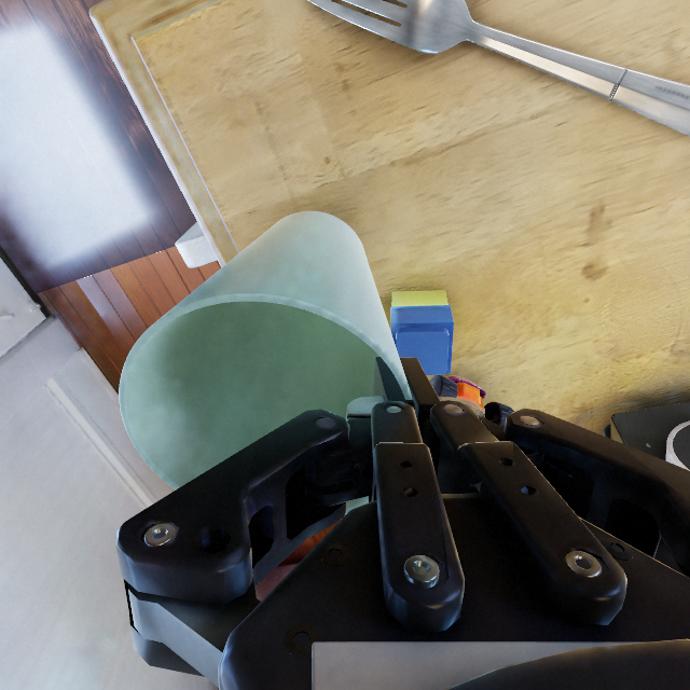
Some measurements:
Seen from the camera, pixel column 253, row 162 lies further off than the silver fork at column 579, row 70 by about 0.034m.
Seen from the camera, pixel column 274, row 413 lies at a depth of 0.208m.
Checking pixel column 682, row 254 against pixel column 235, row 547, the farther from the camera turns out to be pixel column 682, row 254.
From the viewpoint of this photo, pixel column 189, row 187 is 0.266m away.
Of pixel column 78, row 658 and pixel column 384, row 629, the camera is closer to pixel column 384, row 629.
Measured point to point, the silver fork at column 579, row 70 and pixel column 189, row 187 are 0.198m apart.
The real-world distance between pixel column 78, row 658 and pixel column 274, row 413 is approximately 1.389m.
